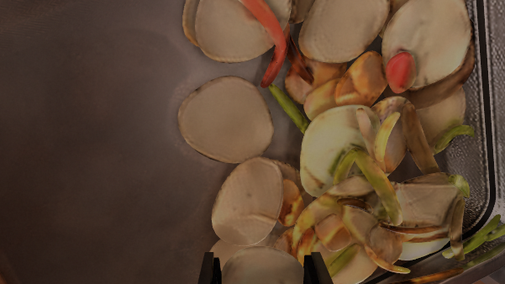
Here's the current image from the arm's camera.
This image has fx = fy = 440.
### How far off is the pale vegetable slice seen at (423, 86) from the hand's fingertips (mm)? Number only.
129

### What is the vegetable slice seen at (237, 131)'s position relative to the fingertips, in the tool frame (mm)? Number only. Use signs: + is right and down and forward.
-11, -48, 53

